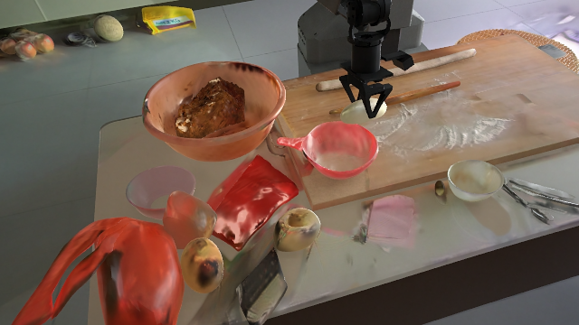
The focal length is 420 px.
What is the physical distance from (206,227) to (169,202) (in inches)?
3.34

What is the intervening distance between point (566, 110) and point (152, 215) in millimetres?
1030

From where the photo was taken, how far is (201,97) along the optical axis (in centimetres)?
110.9

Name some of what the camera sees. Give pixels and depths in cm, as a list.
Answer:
- minced filling (212, 102): 108.0 cm
- red packet (255, 183): 93.1 cm
- pink paper sheet (380, 223): 85.0 cm
- pale oval dough ball (354, 113): 87.4 cm
- red handled bowl (339, 142): 100.1 cm
- dark rectangular slab (269, 291): 74.6 cm

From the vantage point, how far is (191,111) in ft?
3.483

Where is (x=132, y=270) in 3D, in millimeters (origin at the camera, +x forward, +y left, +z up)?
(690, 259, -178)

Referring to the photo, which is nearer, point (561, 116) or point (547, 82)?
point (561, 116)

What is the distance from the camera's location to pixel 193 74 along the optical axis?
3.724 ft

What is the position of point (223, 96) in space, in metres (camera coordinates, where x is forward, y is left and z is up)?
(1.089, 0.171, 0.173)

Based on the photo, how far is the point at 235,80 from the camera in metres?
1.159

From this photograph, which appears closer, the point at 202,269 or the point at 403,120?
the point at 202,269

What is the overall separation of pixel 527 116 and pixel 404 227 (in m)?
0.488

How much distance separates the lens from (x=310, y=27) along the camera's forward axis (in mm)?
1631

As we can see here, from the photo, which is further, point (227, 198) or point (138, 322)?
point (227, 198)

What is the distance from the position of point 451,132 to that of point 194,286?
69.8 centimetres

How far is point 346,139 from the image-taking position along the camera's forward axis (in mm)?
999

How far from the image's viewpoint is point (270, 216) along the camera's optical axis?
865 mm

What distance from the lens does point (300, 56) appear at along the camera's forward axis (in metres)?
1.750
